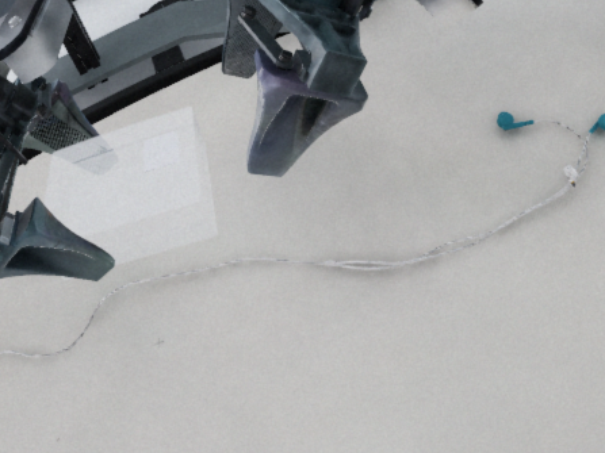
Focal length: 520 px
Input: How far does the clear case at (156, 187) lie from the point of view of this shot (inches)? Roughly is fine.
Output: Roughly 12 inches from the viewpoint.
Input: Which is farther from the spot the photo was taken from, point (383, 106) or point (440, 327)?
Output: point (383, 106)
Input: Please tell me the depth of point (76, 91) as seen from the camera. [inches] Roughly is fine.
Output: 24 inches, roughly.
